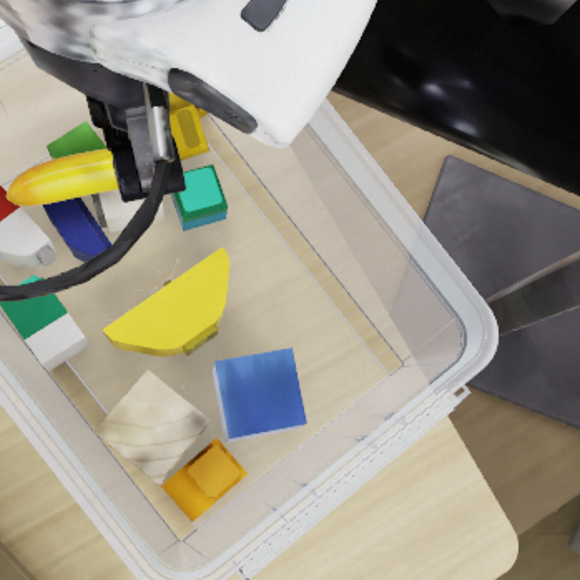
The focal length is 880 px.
- Estimate how far from the lens pixel (421, 547) is.
A. 89 centimeters
B. 29 centimeters
C. 42 centimeters
D. 61 centimeters
- D.
- Compute the depth of the blue toy at (246, 404) in camera coordinates.
A. 132 centimeters
B. 57 centimeters
C. 202 centimeters
D. 87 centimeters
- B.
- What's the z-distance of the orange brick at (198, 497) from the camera?
A. 58 centimeters
B. 95 centimeters
- A.
- Is the green white brick at (44, 323) in excess of 44 centimeters from the lens?
A. No
B. Yes
- B.
- Which is nearer to the camera, would you say: pixel (147, 157) or pixel (39, 167)?
A. pixel (147, 157)
B. pixel (39, 167)
- A.
- Please give distance of pixel (147, 157) from the yellow toy at (93, 175).
A. 22 centimeters
B. 45 centimeters
- A.
- Tell me the distance between the blue toy at (246, 404) and pixel (238, 436). Roughly is fine.
- 2 centimeters
